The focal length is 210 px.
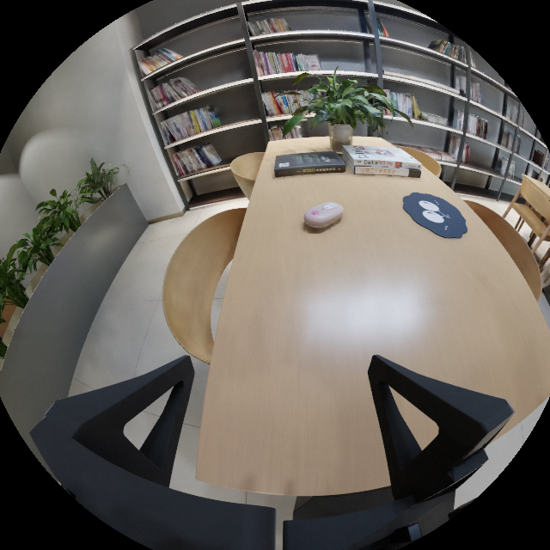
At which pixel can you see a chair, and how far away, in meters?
[214, 241], 0.596 meters

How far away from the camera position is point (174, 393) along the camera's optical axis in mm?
85

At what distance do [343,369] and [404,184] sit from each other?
23.78 inches

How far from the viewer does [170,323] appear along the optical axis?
35.0cm

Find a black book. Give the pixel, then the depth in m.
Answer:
(283, 166), 0.639 m

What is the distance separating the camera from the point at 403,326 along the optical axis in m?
0.259

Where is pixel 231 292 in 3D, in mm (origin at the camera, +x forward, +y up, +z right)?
(354, -31, -75)

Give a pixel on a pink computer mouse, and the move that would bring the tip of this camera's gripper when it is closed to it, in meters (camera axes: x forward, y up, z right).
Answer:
[330, 209], offset (0.327, 0.194, 0.118)

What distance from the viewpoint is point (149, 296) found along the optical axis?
1.431 metres

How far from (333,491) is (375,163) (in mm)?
796

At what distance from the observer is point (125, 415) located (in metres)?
0.045

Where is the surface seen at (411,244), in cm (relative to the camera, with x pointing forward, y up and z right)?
(36.2, 6.3, 28.2)

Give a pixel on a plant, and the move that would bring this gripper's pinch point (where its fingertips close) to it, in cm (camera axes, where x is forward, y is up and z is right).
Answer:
(348,107), offset (43.8, 64.7, 25.9)

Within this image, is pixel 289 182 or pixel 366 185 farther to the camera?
pixel 289 182

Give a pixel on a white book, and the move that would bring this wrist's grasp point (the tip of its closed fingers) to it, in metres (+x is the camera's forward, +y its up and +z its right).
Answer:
(370,154), offset (0.494, 0.478, 0.337)

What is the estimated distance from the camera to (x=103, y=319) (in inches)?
53.10

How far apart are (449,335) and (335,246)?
0.872 ft

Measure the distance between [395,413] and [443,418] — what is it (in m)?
0.040

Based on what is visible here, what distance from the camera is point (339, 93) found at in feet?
1.865

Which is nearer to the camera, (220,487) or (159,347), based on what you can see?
(220,487)

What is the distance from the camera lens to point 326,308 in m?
0.305

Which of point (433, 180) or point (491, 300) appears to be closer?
point (491, 300)
